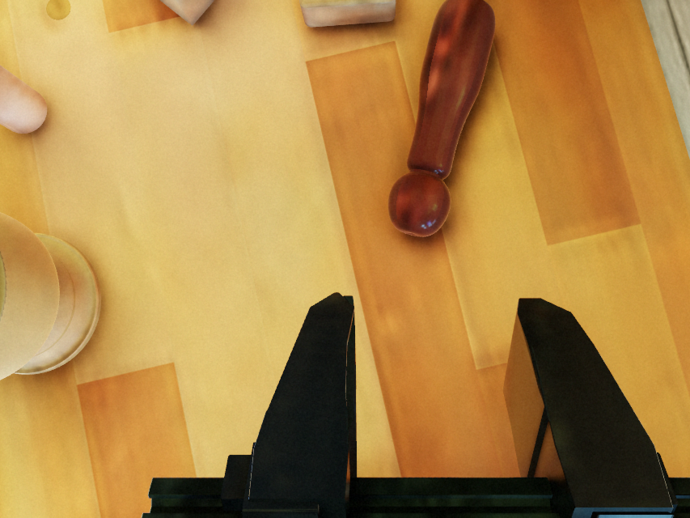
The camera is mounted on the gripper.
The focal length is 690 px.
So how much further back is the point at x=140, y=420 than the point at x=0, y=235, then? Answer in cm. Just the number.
4.6
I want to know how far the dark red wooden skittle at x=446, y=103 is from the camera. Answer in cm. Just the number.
20.0
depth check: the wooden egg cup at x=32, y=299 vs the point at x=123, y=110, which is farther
point at x=123, y=110
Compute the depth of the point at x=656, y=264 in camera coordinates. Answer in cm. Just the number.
20.9
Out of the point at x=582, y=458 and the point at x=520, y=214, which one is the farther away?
point at x=520, y=214
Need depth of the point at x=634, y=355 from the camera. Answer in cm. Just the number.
20.6
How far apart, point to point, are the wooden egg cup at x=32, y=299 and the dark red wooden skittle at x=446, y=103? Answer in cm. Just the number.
12.2
